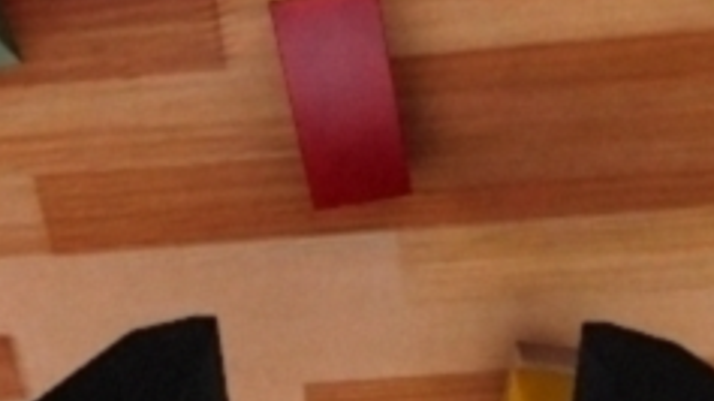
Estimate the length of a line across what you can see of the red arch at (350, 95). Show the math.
True span ≈ 2.9 cm
Opposite edges: (292, 107), (394, 87)
Apparent span = sqrt((394 - 292)^2 + (107 - 87)^2) = 104 px
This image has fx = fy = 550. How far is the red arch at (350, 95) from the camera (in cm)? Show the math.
Distance from the camera = focal length * true span / apparent span = 550 * 2.9 / 104 = 15.3 cm
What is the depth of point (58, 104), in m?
0.186
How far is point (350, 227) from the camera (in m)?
0.197
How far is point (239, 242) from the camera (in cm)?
19.9
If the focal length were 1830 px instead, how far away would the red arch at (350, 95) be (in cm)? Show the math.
Distance from the camera = focal length * true span / apparent span = 1830 * 2.9 / 104 = 51.0 cm
